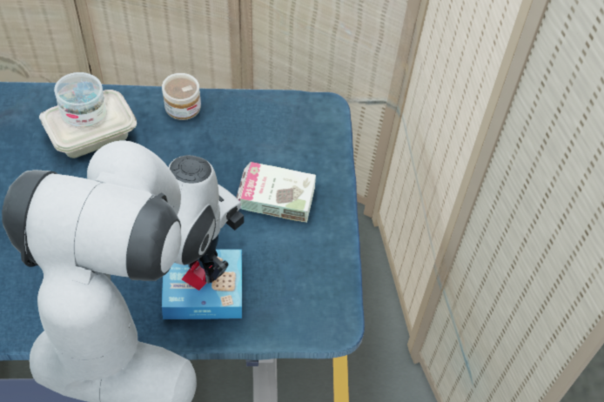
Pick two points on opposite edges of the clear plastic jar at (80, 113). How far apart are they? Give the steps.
True span ≈ 9.6 cm
Opposite edges: (60, 116), (106, 110)
Apparent span = √((106 − 60)² + (116 − 110)²) = 46 px
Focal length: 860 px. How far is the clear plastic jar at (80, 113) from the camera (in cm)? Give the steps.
Distance from the camera = focal length × true span ÷ apparent span = 860 × 9.6 ÷ 46 = 179.5 cm
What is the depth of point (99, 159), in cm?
111.3
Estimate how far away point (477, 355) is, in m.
2.15
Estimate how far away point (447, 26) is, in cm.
190.8
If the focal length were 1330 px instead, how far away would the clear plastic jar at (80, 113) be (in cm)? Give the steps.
Distance from the camera = focal length × true span ÷ apparent span = 1330 × 9.6 ÷ 46 = 277.6 cm
